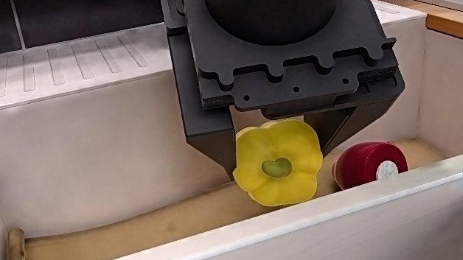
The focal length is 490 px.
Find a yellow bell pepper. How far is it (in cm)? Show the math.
Position in the image: (273, 155)
Endpoints: (236, 168), (322, 157)
Size in the image = sqrt((322 - 236)**2 + (168 - 157)**2) = 87 px
Real size ~ 4.6 cm
Distance = focal length * real size / size in the image = 490 * 4.6 / 87 = 25.9 cm
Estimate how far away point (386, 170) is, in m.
0.298
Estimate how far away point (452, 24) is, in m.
0.335
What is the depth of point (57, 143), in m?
0.308
